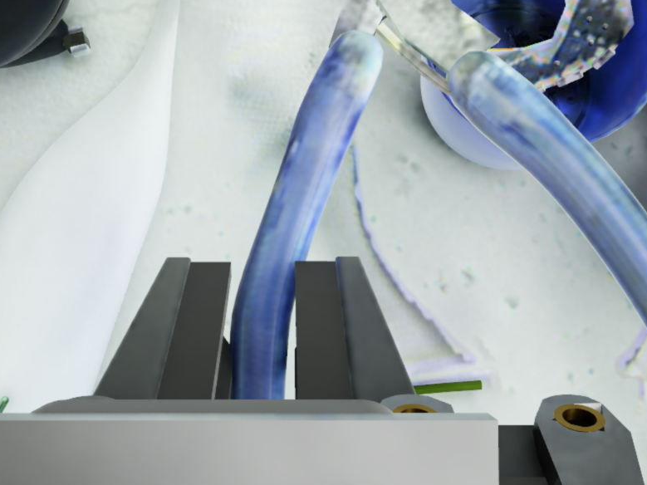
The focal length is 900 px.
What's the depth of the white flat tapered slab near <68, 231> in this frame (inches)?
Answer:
It's roughly 11.0in from the lens.
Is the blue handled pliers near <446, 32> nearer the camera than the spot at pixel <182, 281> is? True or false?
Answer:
False
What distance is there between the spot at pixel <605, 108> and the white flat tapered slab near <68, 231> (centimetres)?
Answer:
I'd say 16.9cm.
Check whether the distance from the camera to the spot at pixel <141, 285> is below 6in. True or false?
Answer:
False
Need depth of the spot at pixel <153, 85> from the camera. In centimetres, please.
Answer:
28.9cm or so.
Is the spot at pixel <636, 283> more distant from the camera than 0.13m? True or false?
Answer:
True
